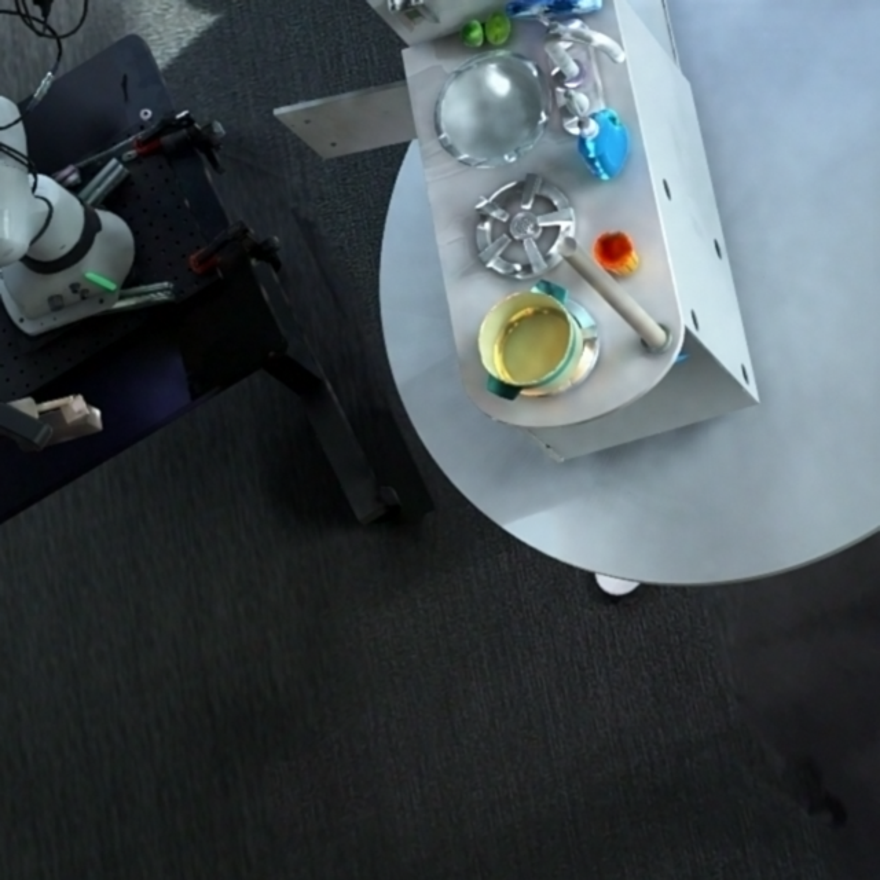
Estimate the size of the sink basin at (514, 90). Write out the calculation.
True span ≈ 16.6 cm
Edge pixels: (448, 153), (536, 64)
Span in the image = √((536 − 448)² + (153 − 64)²) = 125 px
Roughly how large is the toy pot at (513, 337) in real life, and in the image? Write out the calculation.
True span ≈ 13.3 cm
Edge pixels: (520, 292), (541, 394)
Span in the image = √((541 − 520)² + (394 − 292)²) = 104 px
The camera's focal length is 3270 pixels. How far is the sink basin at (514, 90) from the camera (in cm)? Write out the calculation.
Distance from the camera = focal length × true span ÷ span in the image = 3270 × 16.6 ÷ 125 = 434.3 cm
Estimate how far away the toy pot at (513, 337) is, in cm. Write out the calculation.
Distance from the camera = focal length × true span ÷ span in the image = 3270 × 13.3 ÷ 104 = 418.2 cm
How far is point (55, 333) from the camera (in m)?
4.921
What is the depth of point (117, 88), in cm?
504.2
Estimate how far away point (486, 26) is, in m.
4.350
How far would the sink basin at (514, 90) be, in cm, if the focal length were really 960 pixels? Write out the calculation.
Distance from the camera = focal length × true span ÷ span in the image = 960 × 16.6 ÷ 125 = 127.5 cm
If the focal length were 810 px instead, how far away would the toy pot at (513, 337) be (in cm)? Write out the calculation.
Distance from the camera = focal length × true span ÷ span in the image = 810 × 13.3 ÷ 104 = 103.6 cm
